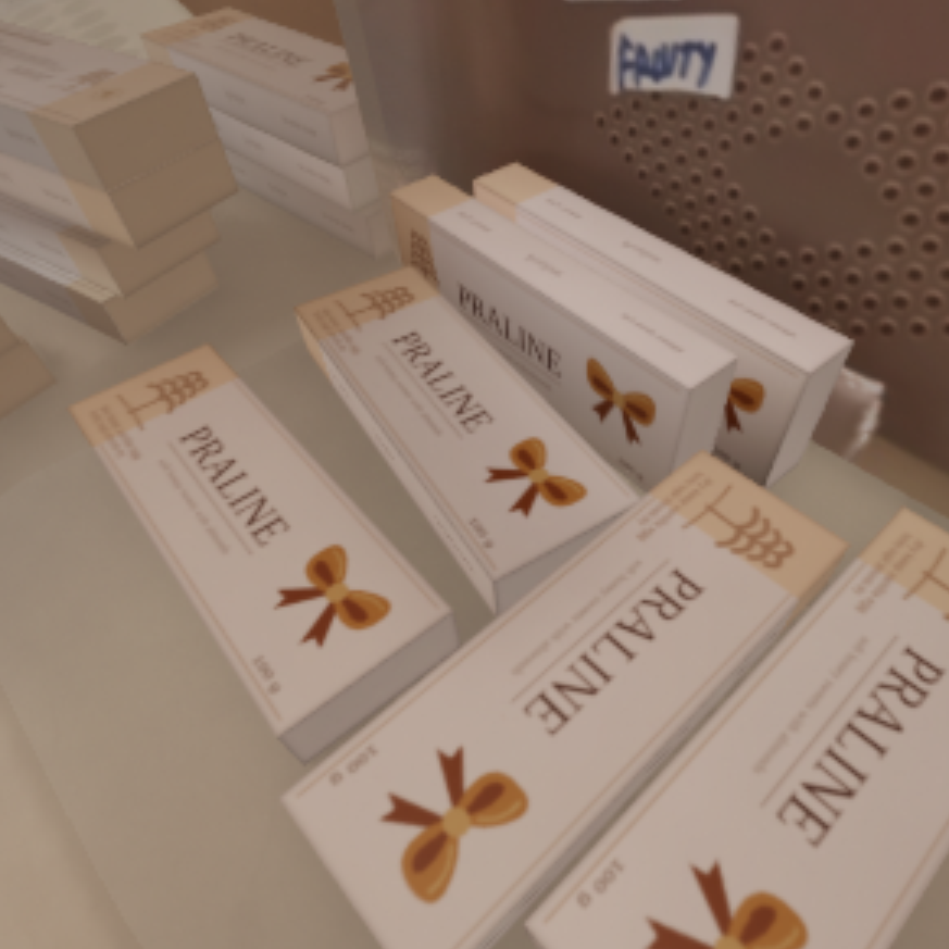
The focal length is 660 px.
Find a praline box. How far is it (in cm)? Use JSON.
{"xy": [396, 816], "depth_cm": 14.3}
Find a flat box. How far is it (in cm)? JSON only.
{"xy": [239, 484], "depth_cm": 20.2}
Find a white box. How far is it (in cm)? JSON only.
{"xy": [761, 422], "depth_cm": 20.4}
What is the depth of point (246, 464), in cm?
20.7
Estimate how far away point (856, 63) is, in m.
0.174
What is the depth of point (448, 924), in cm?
13.1
